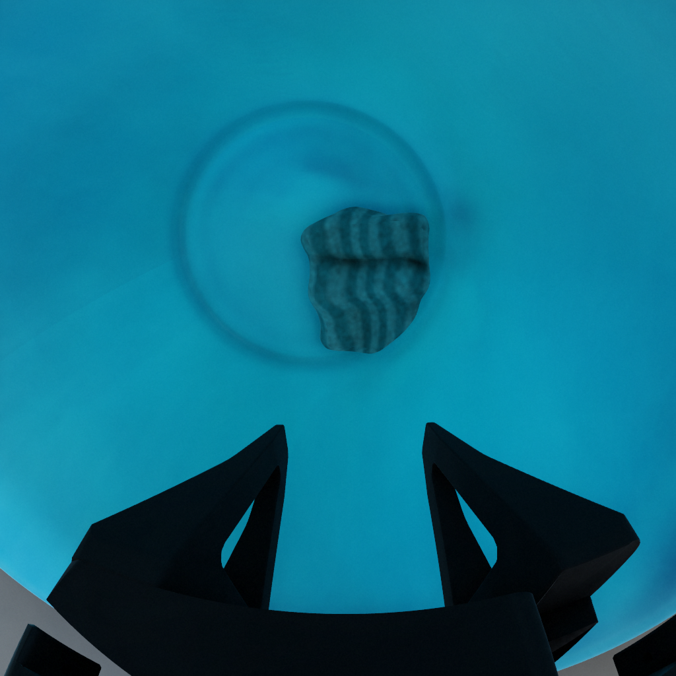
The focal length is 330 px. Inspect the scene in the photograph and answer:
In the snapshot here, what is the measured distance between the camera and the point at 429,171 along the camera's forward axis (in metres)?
0.222

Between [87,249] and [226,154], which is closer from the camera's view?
[87,249]

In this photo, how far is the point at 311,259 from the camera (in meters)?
0.253

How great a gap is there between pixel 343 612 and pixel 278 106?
0.331 meters

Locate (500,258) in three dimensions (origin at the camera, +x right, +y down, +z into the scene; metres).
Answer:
(0.088, -0.043, 0.162)

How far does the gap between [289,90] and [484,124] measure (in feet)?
0.475

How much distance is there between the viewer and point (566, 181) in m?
0.083

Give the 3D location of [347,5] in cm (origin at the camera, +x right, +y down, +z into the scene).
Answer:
(0.3, -11.9, 7.6)

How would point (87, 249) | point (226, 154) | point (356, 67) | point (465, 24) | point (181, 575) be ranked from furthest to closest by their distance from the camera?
1. point (226, 154)
2. point (87, 249)
3. point (356, 67)
4. point (465, 24)
5. point (181, 575)

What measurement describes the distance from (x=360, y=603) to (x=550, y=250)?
18.6cm

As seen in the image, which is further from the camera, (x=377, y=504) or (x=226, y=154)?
(x=226, y=154)

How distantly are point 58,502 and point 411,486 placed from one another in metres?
0.203

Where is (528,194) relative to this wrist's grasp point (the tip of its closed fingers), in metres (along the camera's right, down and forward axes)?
(0.072, -0.094, 0.000)

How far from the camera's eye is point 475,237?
0.189m

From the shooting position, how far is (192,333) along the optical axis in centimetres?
27.6

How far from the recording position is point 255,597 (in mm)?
70

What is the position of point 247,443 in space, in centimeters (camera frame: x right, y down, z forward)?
(-6.7, 7.8, 23.1)

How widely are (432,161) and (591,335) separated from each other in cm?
16.4

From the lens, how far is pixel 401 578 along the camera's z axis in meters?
0.132

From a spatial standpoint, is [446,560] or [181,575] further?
[446,560]

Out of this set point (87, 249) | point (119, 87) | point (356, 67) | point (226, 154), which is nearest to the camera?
point (119, 87)

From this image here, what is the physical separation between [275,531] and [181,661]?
0.069m

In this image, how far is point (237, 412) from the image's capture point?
0.828 feet

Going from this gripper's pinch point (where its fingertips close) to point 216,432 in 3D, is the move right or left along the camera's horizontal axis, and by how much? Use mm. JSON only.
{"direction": "left", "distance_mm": 96}

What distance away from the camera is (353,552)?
15.7cm

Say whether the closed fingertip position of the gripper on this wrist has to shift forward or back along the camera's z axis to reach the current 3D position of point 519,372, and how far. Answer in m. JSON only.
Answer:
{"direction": "forward", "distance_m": 0.031}

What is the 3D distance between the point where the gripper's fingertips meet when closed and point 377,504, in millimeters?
92
